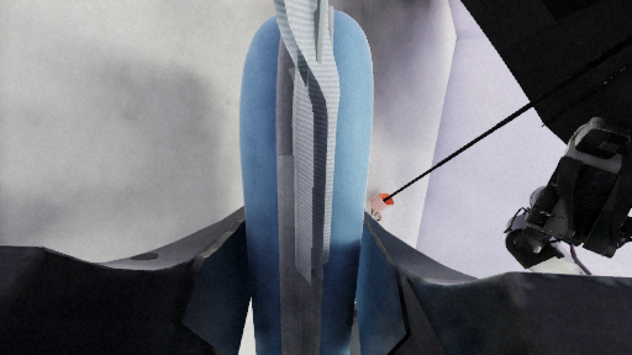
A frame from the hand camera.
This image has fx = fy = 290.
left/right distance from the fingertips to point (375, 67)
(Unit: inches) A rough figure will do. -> 3 in to the right to line up with point (375, 67).
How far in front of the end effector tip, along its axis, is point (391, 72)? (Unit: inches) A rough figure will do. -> Roughly 15 in.
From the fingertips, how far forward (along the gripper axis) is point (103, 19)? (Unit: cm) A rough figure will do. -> 7 cm.
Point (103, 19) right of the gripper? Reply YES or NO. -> NO
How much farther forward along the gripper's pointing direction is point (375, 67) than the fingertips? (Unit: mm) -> Close to 325 mm.
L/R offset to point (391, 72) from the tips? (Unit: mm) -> About 116 mm to the right.
